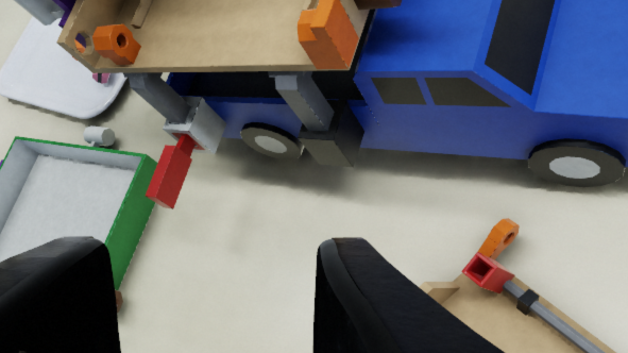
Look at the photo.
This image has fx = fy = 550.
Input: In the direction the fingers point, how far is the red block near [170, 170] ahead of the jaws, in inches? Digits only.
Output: 10.3
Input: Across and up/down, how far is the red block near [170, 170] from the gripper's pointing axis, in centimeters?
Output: 5.9 to the left, 6.8 down
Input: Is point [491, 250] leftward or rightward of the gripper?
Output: right
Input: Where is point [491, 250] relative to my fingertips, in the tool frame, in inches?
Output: 4.5 to the right, 3.4 down, 7.4 forward
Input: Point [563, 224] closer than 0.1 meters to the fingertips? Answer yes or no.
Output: No
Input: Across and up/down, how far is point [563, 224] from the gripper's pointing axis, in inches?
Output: 6.1 to the right, 3.0 down
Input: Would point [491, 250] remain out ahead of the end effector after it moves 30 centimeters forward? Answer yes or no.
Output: No
